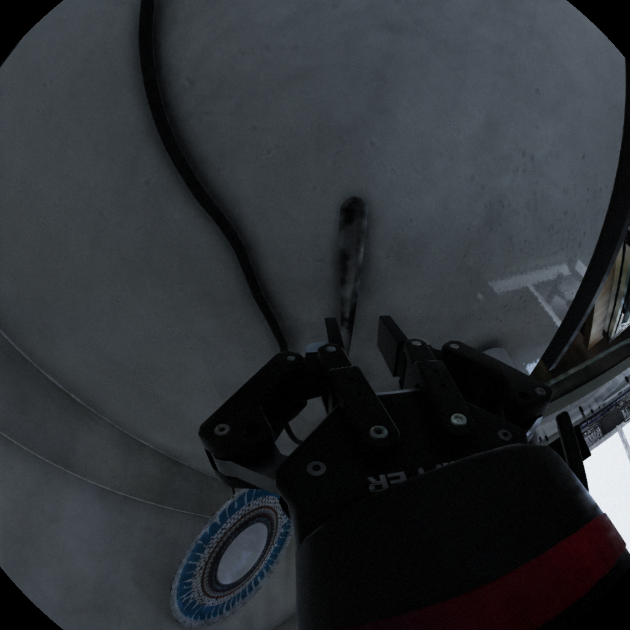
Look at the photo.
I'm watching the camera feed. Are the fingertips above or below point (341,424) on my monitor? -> above
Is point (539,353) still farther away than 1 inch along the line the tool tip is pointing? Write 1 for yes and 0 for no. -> 1
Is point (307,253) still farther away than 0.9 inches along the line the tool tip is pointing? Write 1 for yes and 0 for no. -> 0
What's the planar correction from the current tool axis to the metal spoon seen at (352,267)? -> left by 0.1 inches; up by 1.5 inches
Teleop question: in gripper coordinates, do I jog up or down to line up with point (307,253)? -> up
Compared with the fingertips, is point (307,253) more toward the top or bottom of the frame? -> top
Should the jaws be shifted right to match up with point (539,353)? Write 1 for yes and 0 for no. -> 1
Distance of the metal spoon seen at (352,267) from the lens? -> 6.4 inches
